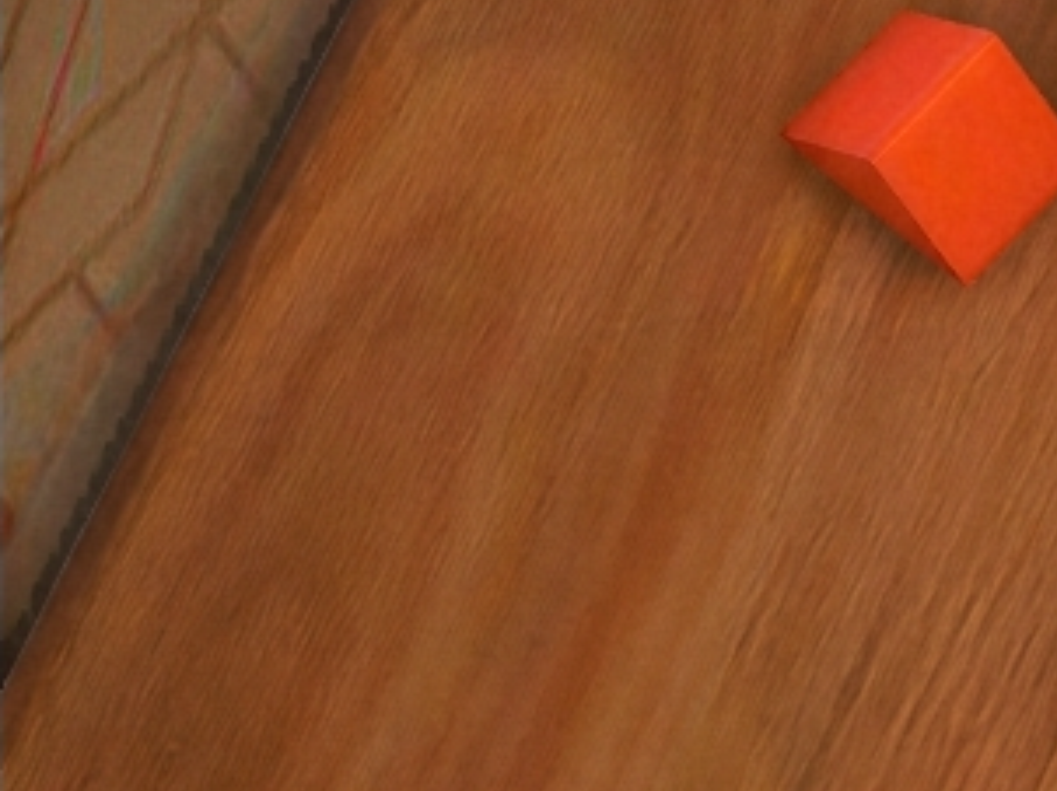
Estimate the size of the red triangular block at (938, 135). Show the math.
Actual size ≈ 3.9 cm
Opposite edges: (857, 54), (1028, 225)
Size in the image = sqrt((1028 - 857)^2 + (225 - 54)^2) = 242 px
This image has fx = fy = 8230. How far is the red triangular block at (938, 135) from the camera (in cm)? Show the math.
Depth = focal length * actual size / size in the image = 8230 * 3.9 / 242 = 132.6 cm
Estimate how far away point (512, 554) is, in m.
1.263
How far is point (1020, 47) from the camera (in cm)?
129.5
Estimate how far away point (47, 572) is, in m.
1.293
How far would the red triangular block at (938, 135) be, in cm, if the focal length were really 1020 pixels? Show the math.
Depth = focal length * actual size / size in the image = 1020 * 3.9 / 242 = 16.4 cm
